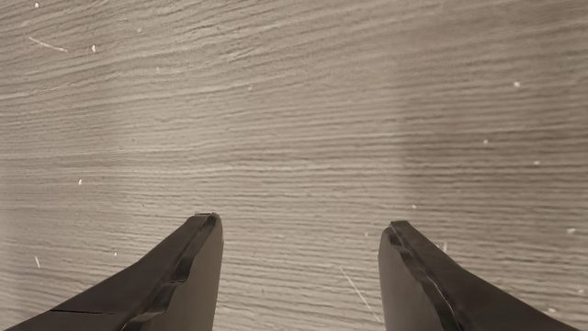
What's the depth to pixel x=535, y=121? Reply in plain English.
It's 208 millimeters away.
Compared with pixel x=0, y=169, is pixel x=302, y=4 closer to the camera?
Yes.
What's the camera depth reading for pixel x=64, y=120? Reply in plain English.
359 millimeters or so.
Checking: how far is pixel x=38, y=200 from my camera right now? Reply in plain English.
I'd say 383 millimeters.
